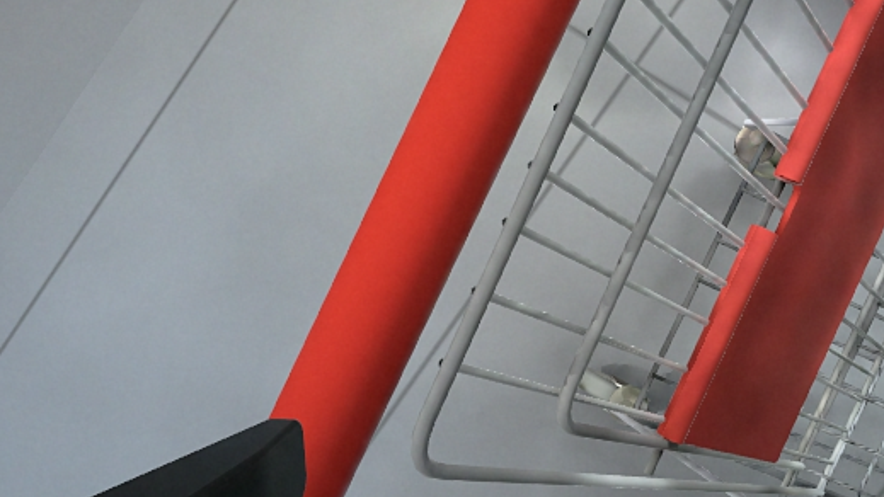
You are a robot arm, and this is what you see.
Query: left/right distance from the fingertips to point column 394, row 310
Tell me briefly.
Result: Should be 4.8 centimetres to the left.
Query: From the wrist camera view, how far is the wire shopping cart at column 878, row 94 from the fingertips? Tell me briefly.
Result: Roughly 40.3 centimetres.
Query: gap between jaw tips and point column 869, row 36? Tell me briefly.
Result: About 37.8 centimetres straight-line.
